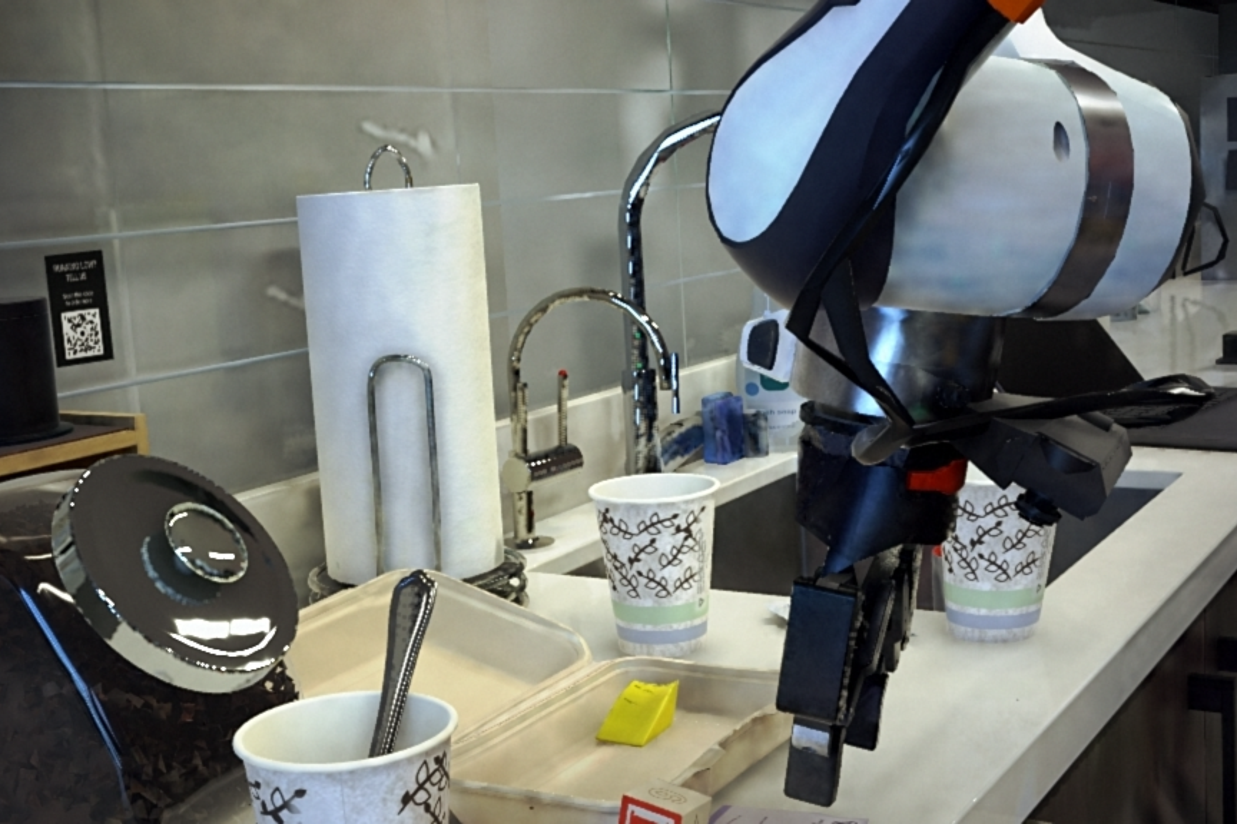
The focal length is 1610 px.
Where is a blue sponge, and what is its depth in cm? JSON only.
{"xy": [723, 444], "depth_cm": 177.0}
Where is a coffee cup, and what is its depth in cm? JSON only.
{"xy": [647, 582], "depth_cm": 107.3}
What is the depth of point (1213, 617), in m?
1.351
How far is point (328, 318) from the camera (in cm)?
116.7
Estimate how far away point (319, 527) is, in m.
1.285
